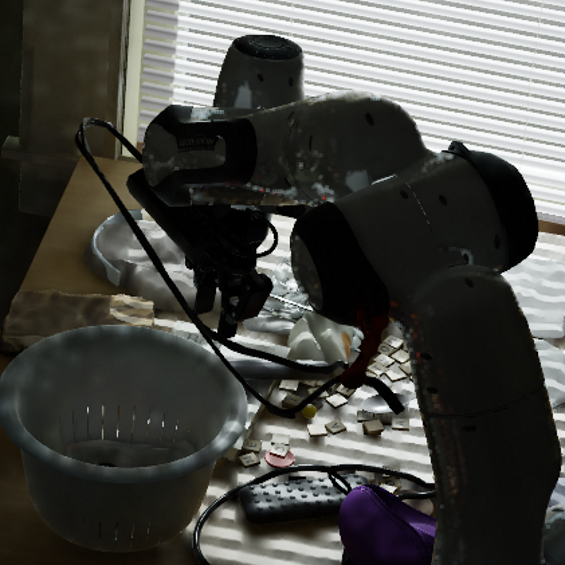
[request] Given the spot at pixel (x=81, y=201) and the purple pouch @ (x=403, y=533), return the one closer to the camera.
[reply] purple pouch @ (x=403, y=533)
[request] Depth reading at the large white container @ (x=129, y=381), in feet? Number only.
[reply] 10.5
[request] How much further away from here is the spot at pixel (x=195, y=439) than the spot at pixel (x=251, y=149), in feet? Number only.
[reply] 1.7
[request] What's the straight distance from the large white container @ (x=129, y=381) over to the spot at pixel (x=400, y=561), in feet? Number only.
[reply] 1.2
[request] Am I right that the spot at pixel (x=113, y=243) is closer to the camera than the spot at pixel (x=481, y=376), or not? Write 1 for yes and 0 for no.
[reply] 0
